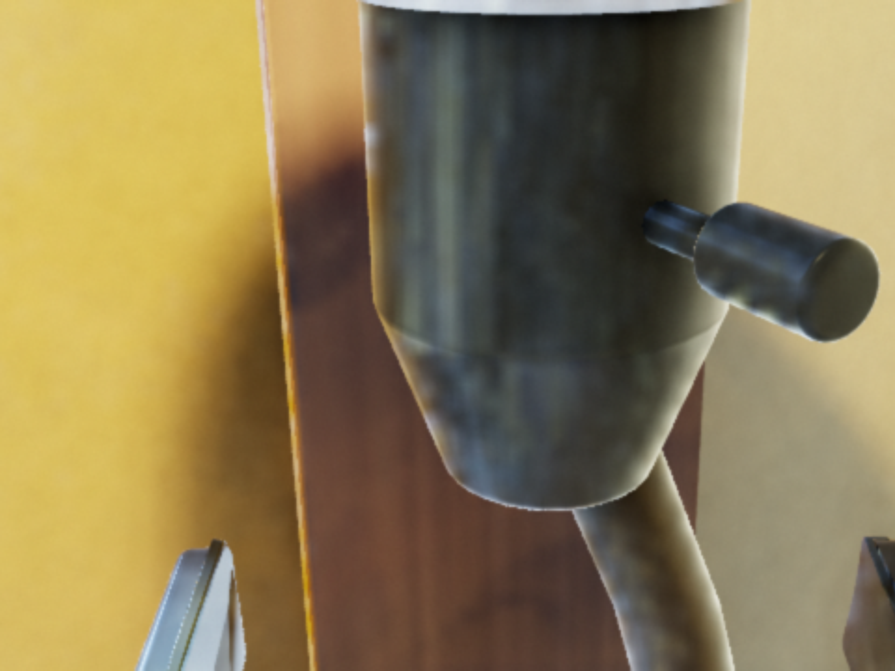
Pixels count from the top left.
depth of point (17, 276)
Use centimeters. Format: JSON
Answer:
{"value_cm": 38.6}
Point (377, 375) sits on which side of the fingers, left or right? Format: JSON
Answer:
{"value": "left"}
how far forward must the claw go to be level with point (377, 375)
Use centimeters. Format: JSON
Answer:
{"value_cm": 25.3}
